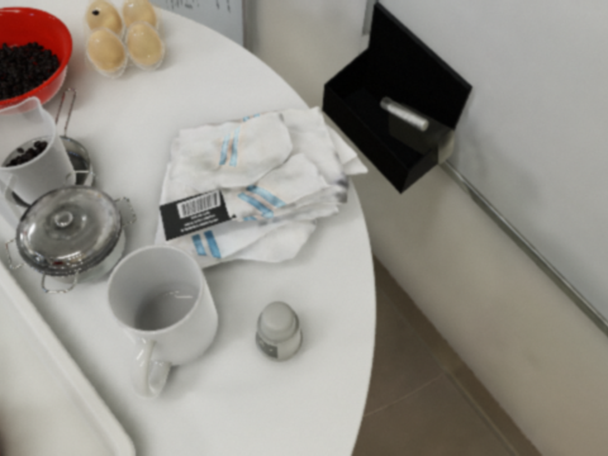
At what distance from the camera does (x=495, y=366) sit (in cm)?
106.5

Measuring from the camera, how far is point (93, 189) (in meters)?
0.55

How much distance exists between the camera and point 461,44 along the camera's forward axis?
2.256 ft

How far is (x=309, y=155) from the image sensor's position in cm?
58.1

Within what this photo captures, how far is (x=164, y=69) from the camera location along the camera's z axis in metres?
0.70

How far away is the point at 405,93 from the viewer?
2.665 feet

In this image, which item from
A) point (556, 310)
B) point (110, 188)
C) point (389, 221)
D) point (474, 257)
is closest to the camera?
point (110, 188)

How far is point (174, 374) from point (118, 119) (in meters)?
0.33

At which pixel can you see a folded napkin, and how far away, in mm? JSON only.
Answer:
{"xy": [265, 198], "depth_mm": 538}

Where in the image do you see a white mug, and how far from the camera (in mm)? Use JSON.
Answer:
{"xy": [174, 309], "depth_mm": 529}

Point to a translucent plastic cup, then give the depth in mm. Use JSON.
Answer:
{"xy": [43, 177], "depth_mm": 546}

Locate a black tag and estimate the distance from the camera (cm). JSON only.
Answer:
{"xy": [188, 215], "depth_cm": 53.5}

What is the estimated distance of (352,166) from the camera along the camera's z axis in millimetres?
607

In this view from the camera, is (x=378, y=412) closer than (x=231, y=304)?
No

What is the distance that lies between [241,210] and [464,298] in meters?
0.65

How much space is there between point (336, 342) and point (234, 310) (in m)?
0.11

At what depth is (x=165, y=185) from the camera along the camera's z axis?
1.939 ft

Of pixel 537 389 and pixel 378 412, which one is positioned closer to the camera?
pixel 537 389

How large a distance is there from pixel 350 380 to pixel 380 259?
2.587 feet

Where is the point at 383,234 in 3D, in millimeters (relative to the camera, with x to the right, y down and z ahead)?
(177, 16, 1200)

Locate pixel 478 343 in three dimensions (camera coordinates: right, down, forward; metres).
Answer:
(0.350, 0.233, 1.080)
